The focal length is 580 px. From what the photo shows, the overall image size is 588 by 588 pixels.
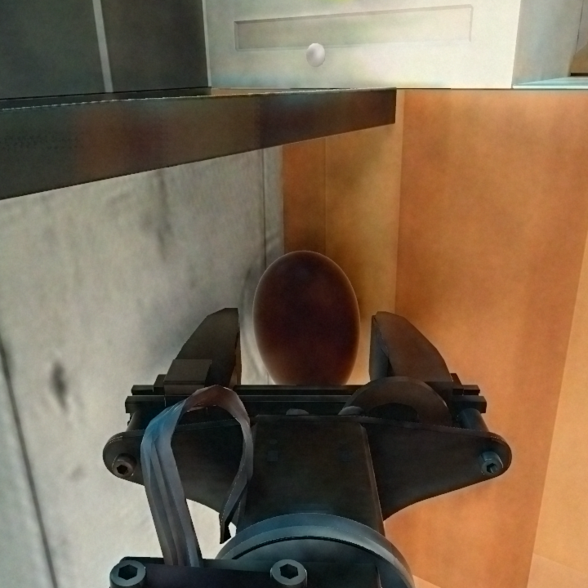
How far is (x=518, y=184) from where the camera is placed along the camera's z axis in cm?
17.7

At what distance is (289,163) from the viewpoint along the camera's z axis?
22.1cm

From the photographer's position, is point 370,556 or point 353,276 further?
point 353,276

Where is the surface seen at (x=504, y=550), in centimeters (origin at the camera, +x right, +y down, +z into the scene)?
(8.1, 9.8, 22.2)

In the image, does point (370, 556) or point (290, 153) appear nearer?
point (370, 556)

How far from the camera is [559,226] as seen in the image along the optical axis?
17.4cm

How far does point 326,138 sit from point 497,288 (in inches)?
3.13

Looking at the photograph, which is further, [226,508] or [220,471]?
[220,471]

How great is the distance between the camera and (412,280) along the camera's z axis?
20.8 cm

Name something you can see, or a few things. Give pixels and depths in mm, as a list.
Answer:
- dark red egg [300,329]: 195 mm

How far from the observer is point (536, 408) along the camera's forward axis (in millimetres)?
197

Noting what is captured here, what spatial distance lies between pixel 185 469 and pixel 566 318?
0.123 meters

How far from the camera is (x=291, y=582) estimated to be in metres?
0.084

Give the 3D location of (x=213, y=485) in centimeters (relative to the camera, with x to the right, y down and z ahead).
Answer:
(-2.1, 4.9, 14.9)

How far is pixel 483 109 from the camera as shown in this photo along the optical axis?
17.6cm

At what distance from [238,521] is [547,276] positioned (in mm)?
123

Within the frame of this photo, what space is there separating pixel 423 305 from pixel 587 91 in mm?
84

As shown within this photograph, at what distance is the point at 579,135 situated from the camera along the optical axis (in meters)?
0.164
